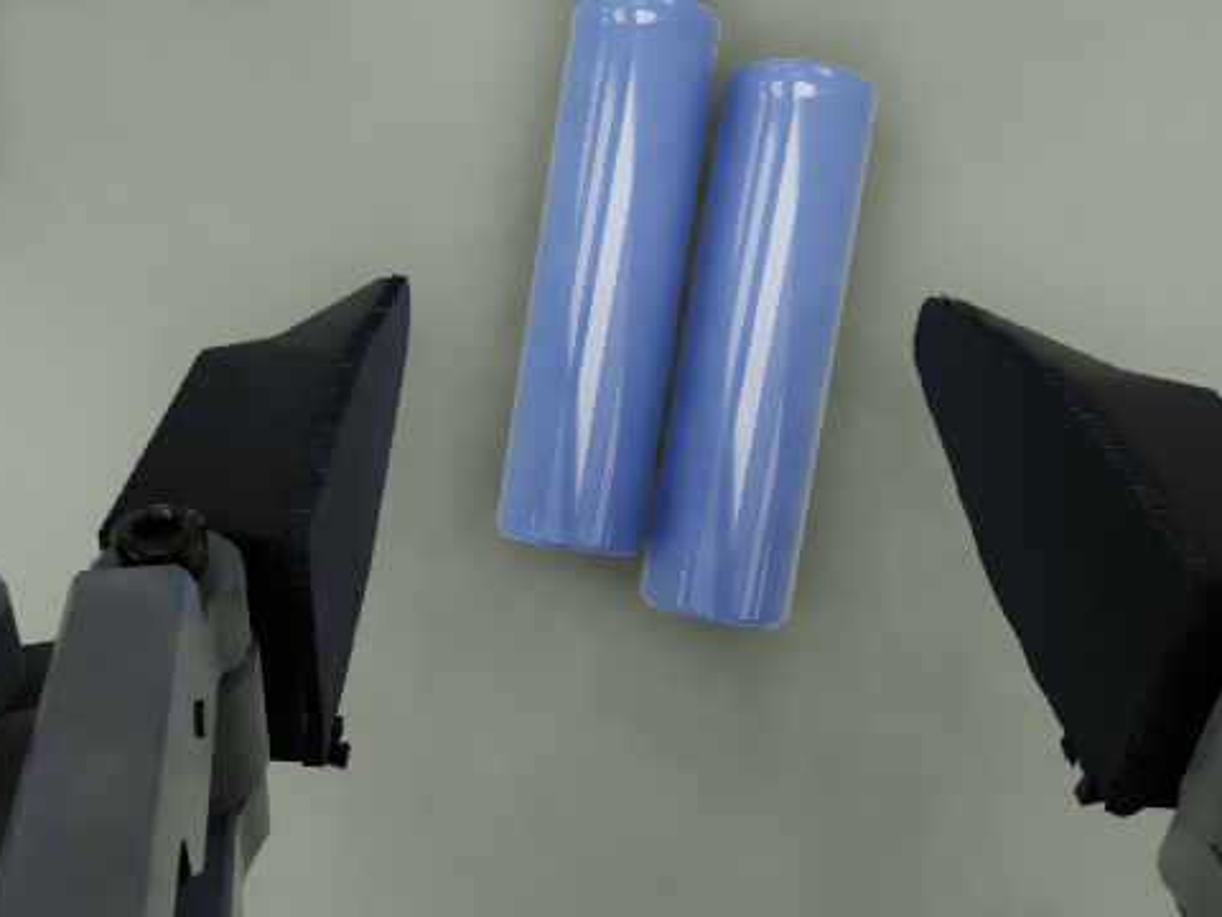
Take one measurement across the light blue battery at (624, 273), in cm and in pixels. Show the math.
Actual size ~ 1.8 cm
Endpoints: (535, 260), (681, 282)
Apparent size = sqrt((681 - 535)**2 + (282 - 260)**2) = 148 px
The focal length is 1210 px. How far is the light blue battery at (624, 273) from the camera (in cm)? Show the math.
Distance = focal length * actual size / apparent size = 1210 * 1.8 / 148 = 14.7 cm
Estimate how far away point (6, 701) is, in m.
0.07
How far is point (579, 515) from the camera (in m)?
0.14
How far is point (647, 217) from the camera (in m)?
0.14
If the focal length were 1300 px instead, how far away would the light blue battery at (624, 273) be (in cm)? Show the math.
Distance = focal length * actual size / apparent size = 1300 * 1.8 / 148 = 15.8 cm
